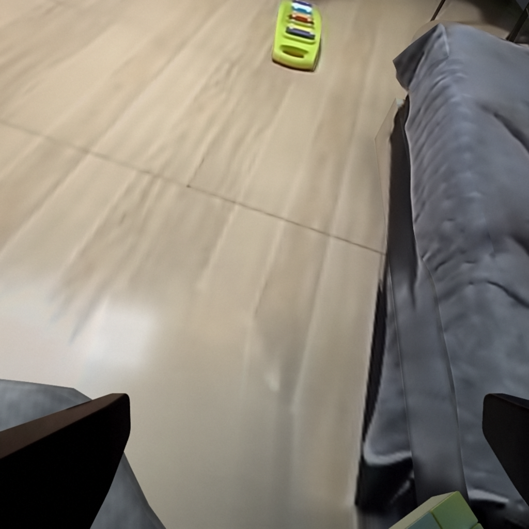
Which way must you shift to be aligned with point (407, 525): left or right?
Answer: right
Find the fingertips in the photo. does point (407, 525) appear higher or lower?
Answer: Lower
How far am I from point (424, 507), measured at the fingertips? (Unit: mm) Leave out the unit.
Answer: 304
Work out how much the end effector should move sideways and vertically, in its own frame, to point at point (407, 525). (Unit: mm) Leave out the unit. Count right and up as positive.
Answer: [97, -176]
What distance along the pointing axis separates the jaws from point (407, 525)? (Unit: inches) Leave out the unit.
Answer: 7.4
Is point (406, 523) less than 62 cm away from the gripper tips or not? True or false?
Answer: True
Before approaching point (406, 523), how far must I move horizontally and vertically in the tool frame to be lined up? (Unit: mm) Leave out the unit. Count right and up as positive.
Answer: [99, -181]
